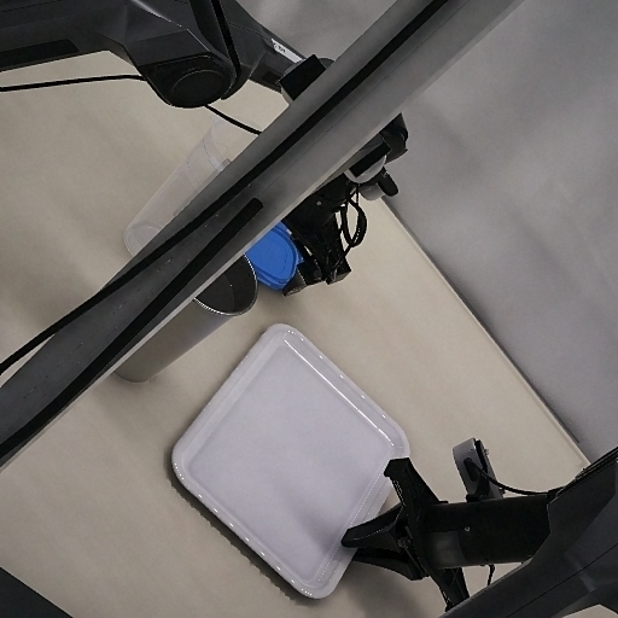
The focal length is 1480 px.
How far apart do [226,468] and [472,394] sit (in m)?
0.39

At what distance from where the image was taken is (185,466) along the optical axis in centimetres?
131.5

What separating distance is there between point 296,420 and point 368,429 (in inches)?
3.62

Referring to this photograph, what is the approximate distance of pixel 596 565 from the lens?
95.7cm

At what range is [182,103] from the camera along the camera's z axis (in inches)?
45.47

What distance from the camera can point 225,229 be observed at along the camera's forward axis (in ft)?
2.65

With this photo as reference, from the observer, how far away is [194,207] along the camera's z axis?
83.0 centimetres

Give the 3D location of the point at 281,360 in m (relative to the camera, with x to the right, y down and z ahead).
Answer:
(-0.027, 0.051, 1.467)

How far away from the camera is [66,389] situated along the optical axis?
2.967 ft

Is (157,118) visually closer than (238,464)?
No

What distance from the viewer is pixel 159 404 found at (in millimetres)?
1341

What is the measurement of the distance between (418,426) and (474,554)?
27.0 cm

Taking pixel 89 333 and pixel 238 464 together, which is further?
pixel 238 464

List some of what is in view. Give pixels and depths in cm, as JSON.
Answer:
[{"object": "white tray", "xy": [258, 474], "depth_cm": 136.4}]

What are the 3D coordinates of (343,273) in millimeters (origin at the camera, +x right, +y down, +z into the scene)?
(34, -35, 1445)

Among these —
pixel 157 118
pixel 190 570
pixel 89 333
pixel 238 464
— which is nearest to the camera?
pixel 89 333

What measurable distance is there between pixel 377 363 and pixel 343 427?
115 millimetres

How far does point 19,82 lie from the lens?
57.34 inches
